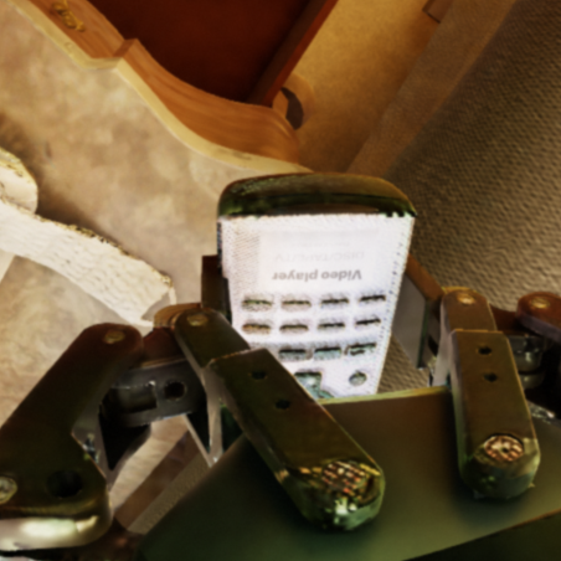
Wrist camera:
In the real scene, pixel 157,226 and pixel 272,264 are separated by 213 millimeters, point to point.
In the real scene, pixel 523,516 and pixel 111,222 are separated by 308 millimeters, point to point.
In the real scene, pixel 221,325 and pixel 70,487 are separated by 50 millimeters, point to point.
